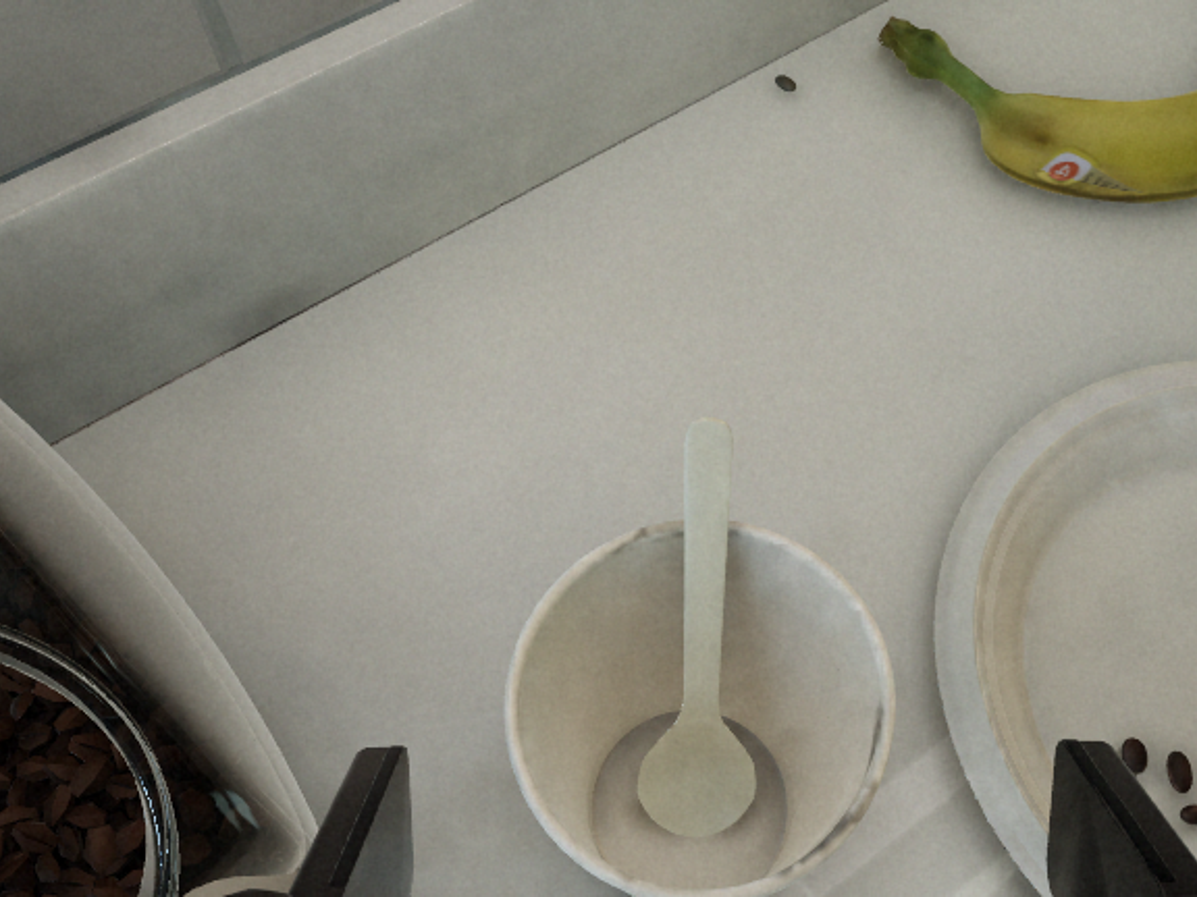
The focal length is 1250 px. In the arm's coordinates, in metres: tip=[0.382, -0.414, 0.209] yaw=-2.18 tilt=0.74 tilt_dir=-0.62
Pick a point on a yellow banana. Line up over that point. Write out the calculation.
Yellow banana: at (1152, 136)
Spot straight below the gripper: (703, 893)
Gap right in the picture ≈ 0.180 m
Gap up in the picture ≈ 0.289 m
Picture right, in the arm's axes = (cos(yaw), sin(yaw)) = (cos(-2.18), sin(-2.18)) = (-0.572, -0.820)
Picture up, in the arm's axes = (-sin(yaw), cos(yaw)) = (0.820, -0.572)
Move = gap right * picture right + gap up * picture up = 0.180 * (-0.572, -0.820) + 0.289 * (0.820, -0.572) = (0.134, -0.313) m
Target = tip + move = (0.382, -0.414) + (0.134, -0.313) = (0.516, -0.727) m
Length of the move = sqrt(0.134^2 + (-0.313)^2) = 0.340 m
Lined up before the move (within 0.02 m)? 0.340 >= 0.02, so no
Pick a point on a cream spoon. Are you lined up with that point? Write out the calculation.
Cream spoon: at (680, 769)
Spot straight below the gripper: (703, 893)
Gap right in the picture ≈ -0.004 m
Gap up in the picture ≈ 0.046 m
Picture right, in the arm's axes = (cos(yaw), sin(yaw)) = (cos(-2.18), sin(-2.18)) = (-0.572, -0.820)
Picture up, in the arm's axes = (-sin(yaw), cos(yaw)) = (0.820, -0.572)
Move = gap right * picture right + gap up * picture up = -0.004 * (-0.572, -0.820) + 0.046 * (0.820, -0.572) = (0.040, -0.023) m
Target = tip + move = (0.382, -0.414) + (0.040, -0.023) = (0.422, -0.437) m
Length of the move = sqrt(0.040^2 + (-0.023)^2) = 0.046 m
Lined up (within 0.02 m)? 0.046 >= 0.02, so no
